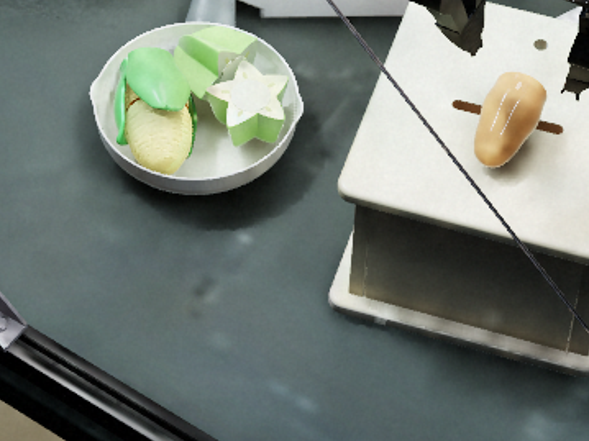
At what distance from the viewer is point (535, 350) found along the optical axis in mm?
1131

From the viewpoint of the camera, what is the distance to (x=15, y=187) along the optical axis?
47.39 inches

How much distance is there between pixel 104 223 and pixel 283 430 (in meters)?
0.168

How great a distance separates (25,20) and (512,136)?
35.7cm

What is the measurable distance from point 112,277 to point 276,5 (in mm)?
210

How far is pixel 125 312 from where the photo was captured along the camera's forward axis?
115.5cm

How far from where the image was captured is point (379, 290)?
1140 mm

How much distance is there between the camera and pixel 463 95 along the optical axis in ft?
3.624

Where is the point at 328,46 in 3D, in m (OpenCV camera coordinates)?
(0.021, -0.105, 1.269)

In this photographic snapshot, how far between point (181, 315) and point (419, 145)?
0.170m

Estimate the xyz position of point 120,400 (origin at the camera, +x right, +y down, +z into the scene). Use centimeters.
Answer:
(-9.1, 9.5, 110.6)

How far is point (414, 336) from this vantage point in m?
1.148

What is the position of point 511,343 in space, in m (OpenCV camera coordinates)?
(0.116, 0.066, 1.133)

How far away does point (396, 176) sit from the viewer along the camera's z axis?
1073 millimetres

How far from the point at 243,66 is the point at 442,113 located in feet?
0.523

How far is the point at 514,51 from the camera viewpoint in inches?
44.21

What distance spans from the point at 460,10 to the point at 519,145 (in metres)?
0.098

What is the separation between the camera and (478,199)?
106.5 cm
